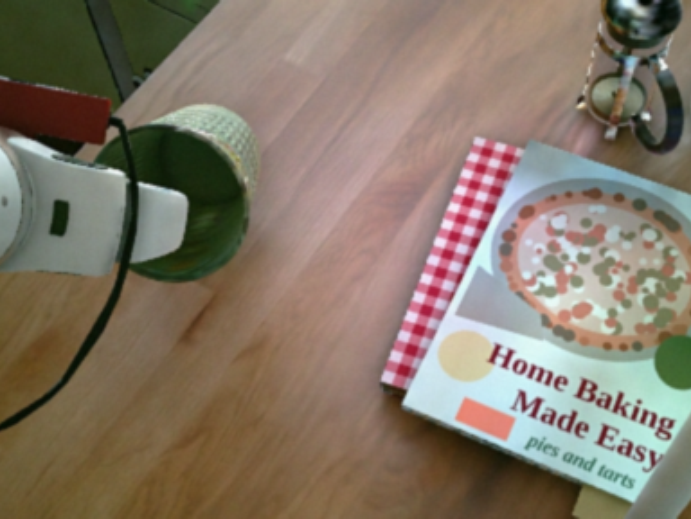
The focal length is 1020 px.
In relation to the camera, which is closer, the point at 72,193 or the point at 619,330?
the point at 72,193

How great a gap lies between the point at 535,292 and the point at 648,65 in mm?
218

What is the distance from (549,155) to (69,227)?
1.507 ft

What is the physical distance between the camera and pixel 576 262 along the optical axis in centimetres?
83.9

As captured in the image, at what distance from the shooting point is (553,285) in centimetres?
82.9

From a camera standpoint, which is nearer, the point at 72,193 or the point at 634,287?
the point at 72,193

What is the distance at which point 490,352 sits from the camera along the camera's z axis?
80.1cm

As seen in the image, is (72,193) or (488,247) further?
(488,247)

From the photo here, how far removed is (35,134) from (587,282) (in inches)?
17.59

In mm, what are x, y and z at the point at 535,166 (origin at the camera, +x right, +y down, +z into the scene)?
(167, -82, 890)

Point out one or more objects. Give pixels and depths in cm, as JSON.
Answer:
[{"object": "french press", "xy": [621, 65], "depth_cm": 86.5}]

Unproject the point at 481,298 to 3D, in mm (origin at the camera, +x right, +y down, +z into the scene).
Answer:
(111, 32, 826)

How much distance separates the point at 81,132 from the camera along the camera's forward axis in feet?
2.058

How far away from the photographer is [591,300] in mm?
820

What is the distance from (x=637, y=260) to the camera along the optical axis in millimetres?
837

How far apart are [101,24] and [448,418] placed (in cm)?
104.5

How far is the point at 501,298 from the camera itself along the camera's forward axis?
825 millimetres

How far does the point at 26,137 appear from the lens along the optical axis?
24.52 inches
